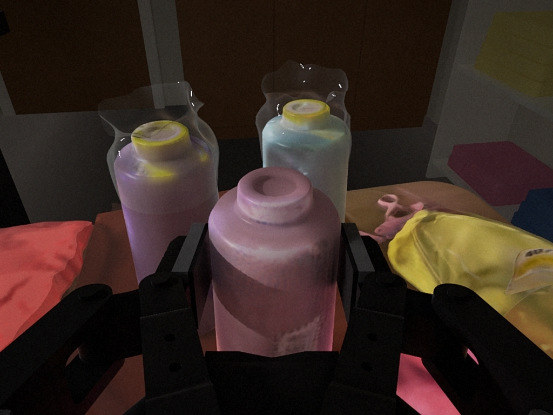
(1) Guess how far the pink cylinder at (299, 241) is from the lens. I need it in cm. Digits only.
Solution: 13.4
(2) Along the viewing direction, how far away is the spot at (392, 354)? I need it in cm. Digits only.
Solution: 8.6
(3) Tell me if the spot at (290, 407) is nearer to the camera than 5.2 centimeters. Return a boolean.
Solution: false
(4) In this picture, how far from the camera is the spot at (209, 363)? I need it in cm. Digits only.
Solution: 9.2
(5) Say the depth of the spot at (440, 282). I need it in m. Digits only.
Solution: 0.261
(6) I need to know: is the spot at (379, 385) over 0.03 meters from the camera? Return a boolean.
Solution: true
